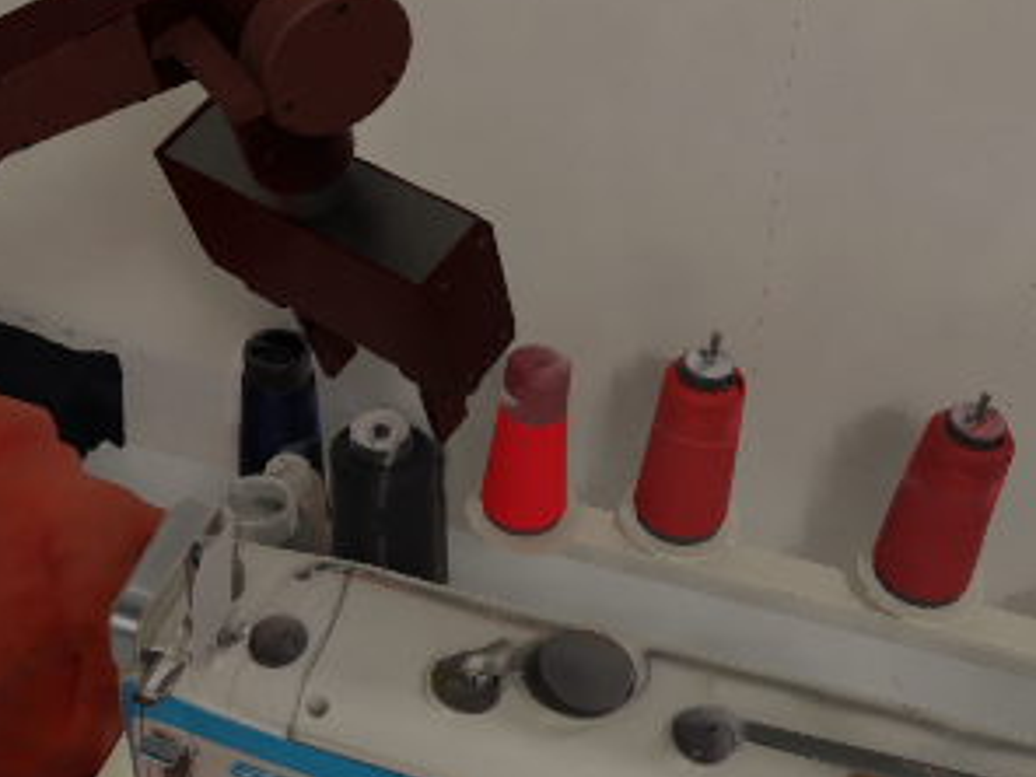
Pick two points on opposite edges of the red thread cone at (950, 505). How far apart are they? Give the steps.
True size: about 5.1 cm
Edge pixels: (896, 487), (990, 519)
Size in pixels = sqrt((990 - 896)^2 + (519 - 487)^2) = 99 px
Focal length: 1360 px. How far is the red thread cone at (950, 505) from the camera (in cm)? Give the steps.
Depth = focal length * true size / size in pixels = 1360 * 5.1 / 99 = 70.1 cm
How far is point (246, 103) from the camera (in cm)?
41.5
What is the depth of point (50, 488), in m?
0.815
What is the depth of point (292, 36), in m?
0.408
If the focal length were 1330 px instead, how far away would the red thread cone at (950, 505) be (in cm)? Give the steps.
Depth = focal length * true size / size in pixels = 1330 * 5.1 / 99 = 68.5 cm
